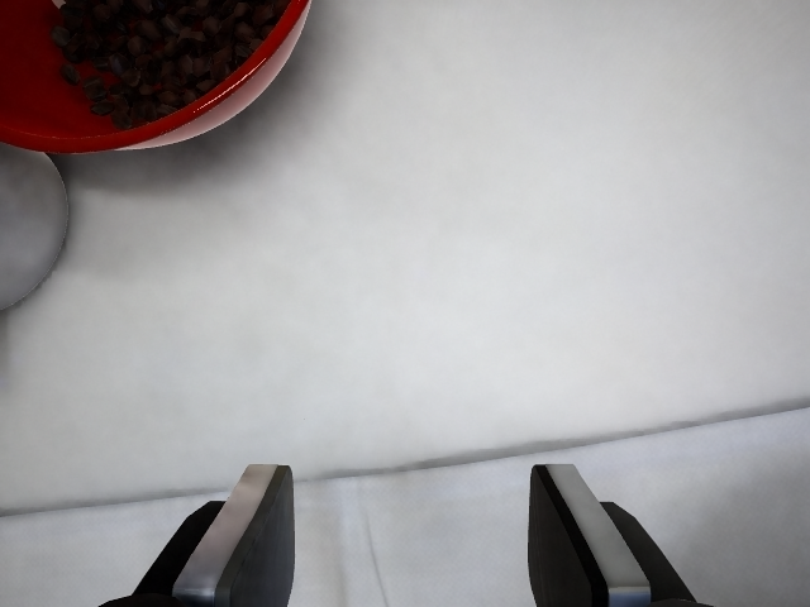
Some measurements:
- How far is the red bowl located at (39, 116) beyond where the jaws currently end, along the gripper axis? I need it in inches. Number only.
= 5.8
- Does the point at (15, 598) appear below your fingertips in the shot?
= Yes
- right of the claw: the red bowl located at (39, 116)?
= No
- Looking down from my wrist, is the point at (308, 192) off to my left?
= Yes
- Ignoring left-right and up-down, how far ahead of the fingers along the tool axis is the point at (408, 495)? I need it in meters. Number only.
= 0.109
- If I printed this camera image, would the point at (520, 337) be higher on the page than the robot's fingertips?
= Yes
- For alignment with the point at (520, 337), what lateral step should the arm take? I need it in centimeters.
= right: 4.2
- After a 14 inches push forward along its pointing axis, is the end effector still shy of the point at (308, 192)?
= No
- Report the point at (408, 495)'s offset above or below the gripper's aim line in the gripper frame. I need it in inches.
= down: 2.0
